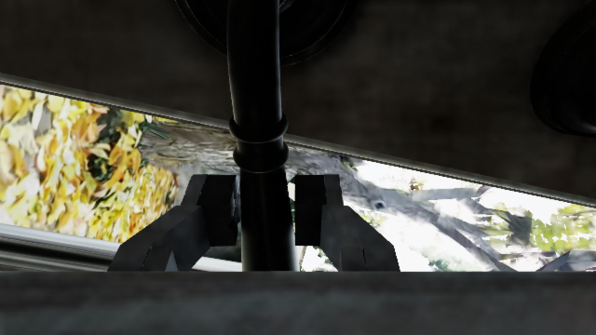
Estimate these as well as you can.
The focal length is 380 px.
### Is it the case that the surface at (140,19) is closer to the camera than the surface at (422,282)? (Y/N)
N

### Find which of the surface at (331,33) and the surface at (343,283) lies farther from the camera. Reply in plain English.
The surface at (331,33), I'd say.

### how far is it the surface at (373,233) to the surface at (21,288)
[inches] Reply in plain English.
They're about 3.1 inches apart.

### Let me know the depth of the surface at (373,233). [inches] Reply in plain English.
Roughly 4.0 inches from the viewpoint.

